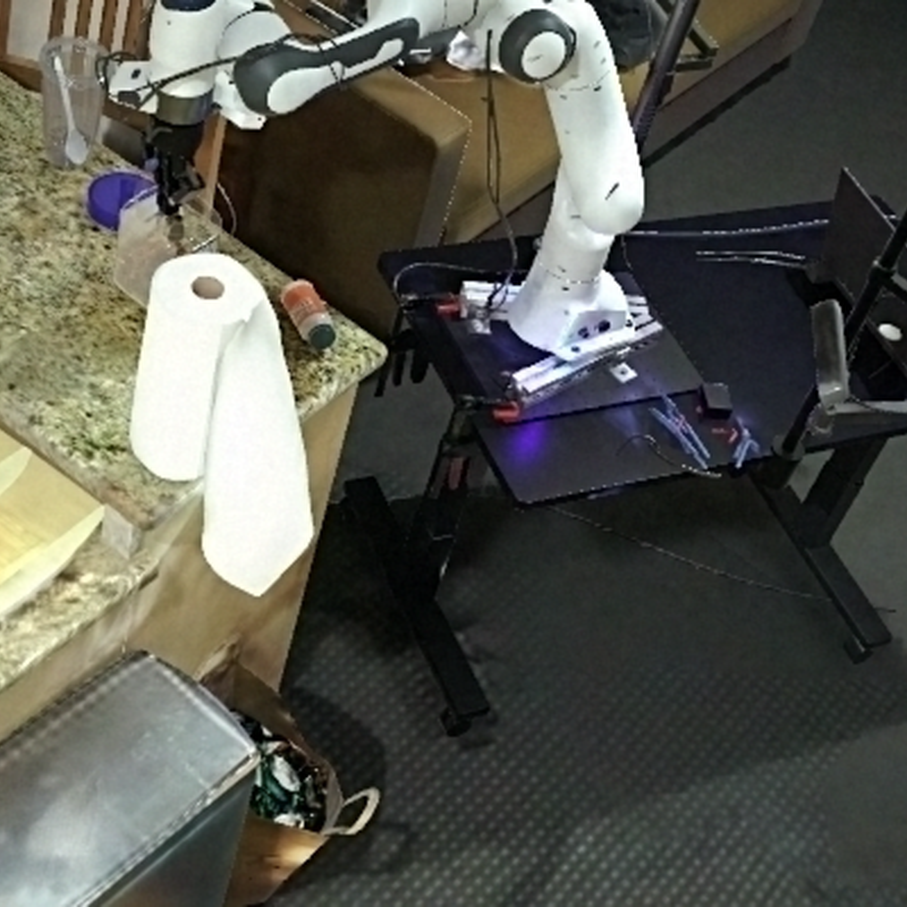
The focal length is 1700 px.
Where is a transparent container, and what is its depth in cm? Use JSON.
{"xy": [64, 89], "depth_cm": 247.3}
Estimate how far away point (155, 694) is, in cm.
236.2
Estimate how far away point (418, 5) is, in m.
2.234
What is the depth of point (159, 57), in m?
2.143
